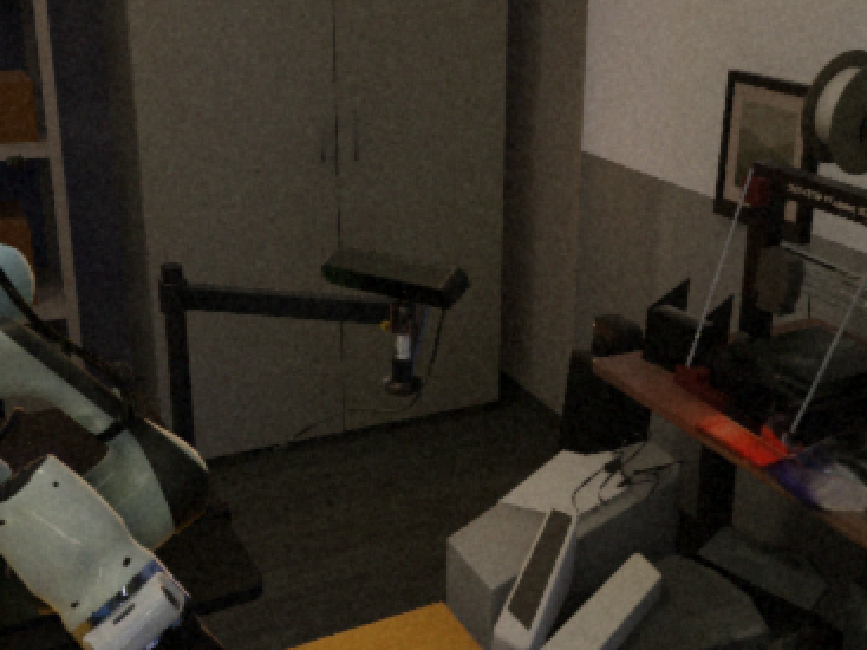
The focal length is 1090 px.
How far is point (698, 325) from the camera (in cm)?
212.2
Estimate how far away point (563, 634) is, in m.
1.897
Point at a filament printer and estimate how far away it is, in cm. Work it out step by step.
Location: (839, 372)
Edge pixels: (772, 443), (862, 187)
Size in pixels = √((862 - 772)² + (443 - 187)²) = 271 px
True size ≈ 47.1 cm
Distance from the camera = focal length × true size / size in pixels = 1090 × 47.1 / 271 = 189.4 cm
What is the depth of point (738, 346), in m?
2.054
